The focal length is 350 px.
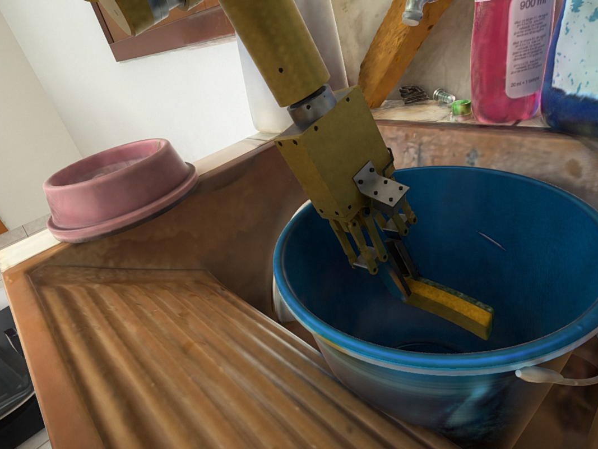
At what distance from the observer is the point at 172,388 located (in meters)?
0.258

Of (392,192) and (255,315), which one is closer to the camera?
(392,192)

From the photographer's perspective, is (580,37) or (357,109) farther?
(580,37)

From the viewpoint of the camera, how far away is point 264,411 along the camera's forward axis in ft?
0.836

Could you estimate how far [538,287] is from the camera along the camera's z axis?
0.372 meters

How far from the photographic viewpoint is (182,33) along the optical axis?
3.518 ft

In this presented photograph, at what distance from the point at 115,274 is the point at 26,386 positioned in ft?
3.874

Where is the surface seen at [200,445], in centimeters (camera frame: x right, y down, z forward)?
(-6.0, 13.4, 21.2)

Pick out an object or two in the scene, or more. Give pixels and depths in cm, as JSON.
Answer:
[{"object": "dark brown coil", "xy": [418, 94], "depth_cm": 60.5}, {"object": "pink plastic bowl", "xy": [134, 168], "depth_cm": 41.7}]

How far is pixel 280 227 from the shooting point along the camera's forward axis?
63.4 cm

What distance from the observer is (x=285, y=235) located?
1.229ft

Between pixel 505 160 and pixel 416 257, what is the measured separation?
0.550ft

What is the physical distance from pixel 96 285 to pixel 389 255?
1.112 feet

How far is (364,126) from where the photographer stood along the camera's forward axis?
320 millimetres

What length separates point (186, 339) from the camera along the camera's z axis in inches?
12.91

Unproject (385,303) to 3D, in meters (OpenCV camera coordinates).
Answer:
(0.127, 0.117, 0.516)

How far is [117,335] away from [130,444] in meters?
0.125

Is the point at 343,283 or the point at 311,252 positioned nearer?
the point at 311,252
